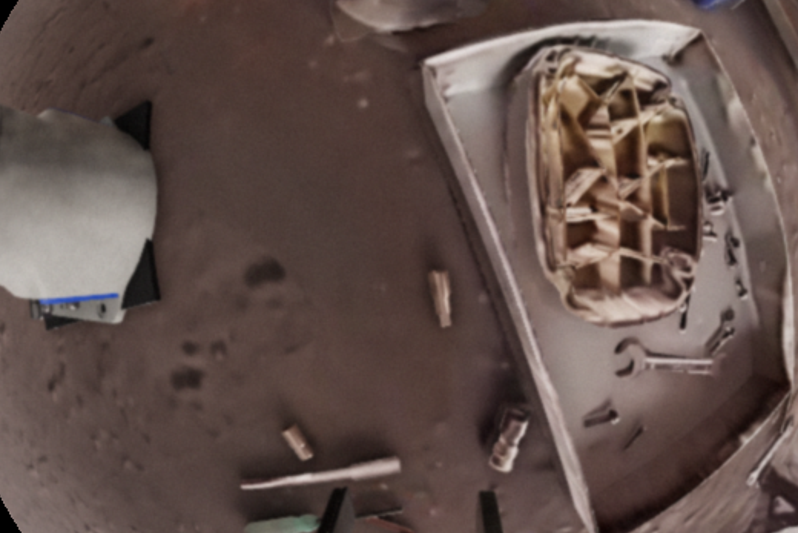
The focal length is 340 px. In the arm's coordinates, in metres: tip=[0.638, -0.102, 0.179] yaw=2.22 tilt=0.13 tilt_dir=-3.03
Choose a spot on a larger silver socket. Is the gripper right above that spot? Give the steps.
Larger silver socket: at (510, 423)
Where the gripper would land: (413, 404)
Offset right in the picture ≈ 0.063 m
Offset up in the picture ≈ -0.010 m
Picture right, in the arm's axes = (cos(yaw), sin(yaw)) = (cos(2.22), sin(2.22)) = (-0.605, 0.797)
Picture up, in the arm's axes = (-sin(yaw), cos(yaw)) = (-0.797, -0.605)
Move = offset right * picture right + offset up * picture up = 0.063 * (-0.605, 0.797) + (-0.010) * (-0.797, -0.605) = (-0.030, 0.056) m
Goal = tip + move = (0.638, -0.102) + (-0.030, 0.056) = (0.608, -0.046) m
Distance to move = sqrt((-0.030)^2 + 0.056^2) = 0.064 m
Lined up (within 0.02 m)? 0.064 >= 0.02, so no
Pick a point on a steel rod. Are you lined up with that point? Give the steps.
Steel rod: at (375, 466)
Where the gripper would land: (413, 404)
Offset right in the picture ≈ -0.026 m
Offset up in the picture ≈ -0.043 m
Picture right, in the arm's axes = (cos(yaw), sin(yaw)) = (cos(2.22), sin(2.22)) = (-0.605, 0.797)
Picture up, in the arm's axes = (-sin(yaw), cos(yaw)) = (-0.797, -0.605)
Move = offset right * picture right + offset up * picture up = -0.026 * (-0.605, 0.797) + (-0.043) * (-0.797, -0.605) = (0.050, 0.005) m
Goal = tip + move = (0.638, -0.102) + (0.050, 0.005) = (0.688, -0.097) m
Distance to move = sqrt(0.050^2 + 0.005^2) = 0.050 m
Lined up (within 0.02 m)? 0.050 >= 0.02, so no
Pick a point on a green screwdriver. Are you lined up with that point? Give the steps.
Green screwdriver: at (278, 527)
Where the gripper would land: (413, 404)
Offset right in the picture ≈ -0.109 m
Offset up in the picture ≈ -0.113 m
Picture right, in the arm's axes = (cos(yaw), sin(yaw)) = (cos(2.22), sin(2.22)) = (-0.605, 0.797)
Picture up, in the arm's axes = (-sin(yaw), cos(yaw)) = (-0.797, -0.605)
Move = offset right * picture right + offset up * picture up = -0.109 * (-0.605, 0.797) + (-0.113) * (-0.797, -0.605) = (0.156, -0.019) m
Goal = tip + move = (0.638, -0.102) + (0.156, -0.019) = (0.794, -0.121) m
Distance to move = sqrt(0.156^2 + (-0.019)^2) = 0.157 m
Lined up (within 0.02 m)? 0.157 >= 0.02, so no
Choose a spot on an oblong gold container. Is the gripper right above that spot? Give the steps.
Oblong gold container: at (588, 149)
Where the gripper would land: (413, 404)
Offset right in the picture ≈ 0.108 m
Offset up in the picture ≈ 0.164 m
Picture right, in the arm's axes = (cos(yaw), sin(yaw)) = (cos(2.22), sin(2.22)) = (-0.605, 0.797)
Picture up, in the arm's axes = (-sin(yaw), cos(yaw)) = (-0.797, -0.605)
Move = offset right * picture right + offset up * picture up = 0.108 * (-0.605, 0.797) + 0.164 * (-0.797, -0.605) = (-0.196, -0.013) m
Goal = tip + move = (0.638, -0.102) + (-0.196, -0.013) = (0.442, -0.115) m
Distance to move = sqrt((-0.196)^2 + (-0.013)^2) = 0.196 m
Lined up (within 0.02 m)? 0.196 >= 0.02, so no
